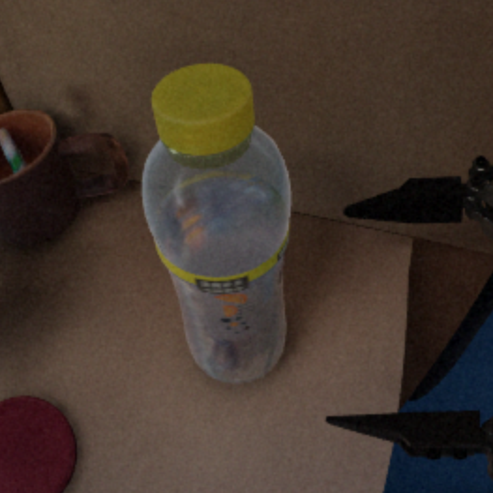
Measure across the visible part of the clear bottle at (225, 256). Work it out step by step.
Actual size ≈ 5.9 cm
Edges: (166, 266), (286, 247)
Size in the image = √((286 - 166)² + (266 - 247)²) = 121 px
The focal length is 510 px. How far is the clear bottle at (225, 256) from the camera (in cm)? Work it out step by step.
Distance from the camera = focal length × actual size / size in the image = 510 × 5.9 / 121 = 24.9 cm
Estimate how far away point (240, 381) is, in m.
0.345
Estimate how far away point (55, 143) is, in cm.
41.5
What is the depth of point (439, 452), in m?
0.161
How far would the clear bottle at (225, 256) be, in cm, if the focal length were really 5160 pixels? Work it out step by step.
Distance from the camera = focal length × actual size / size in the image = 5160 × 5.9 / 121 = 251.6 cm
